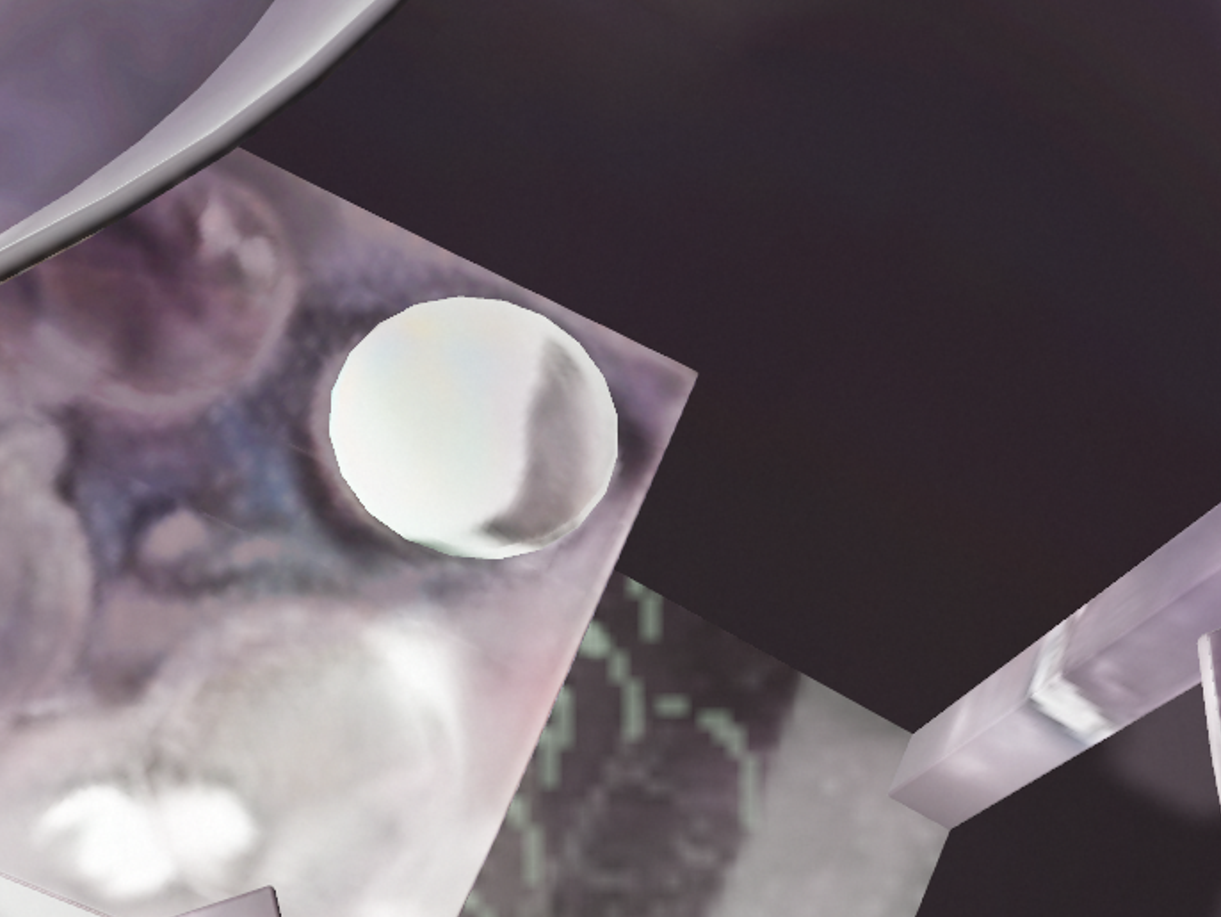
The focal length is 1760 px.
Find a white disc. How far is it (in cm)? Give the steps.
Pixel: (534, 456)
Opposite edges: (329, 428), (617, 428)
Size in the image = 617 − 329 = 288 px
True size ≈ 10.6 cm
Distance from the camera = focal length × true size / size in the image = 1760 × 10.6 / 288 = 64.8 cm
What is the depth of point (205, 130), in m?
0.450
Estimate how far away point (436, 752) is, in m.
0.609
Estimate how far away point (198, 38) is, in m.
0.501
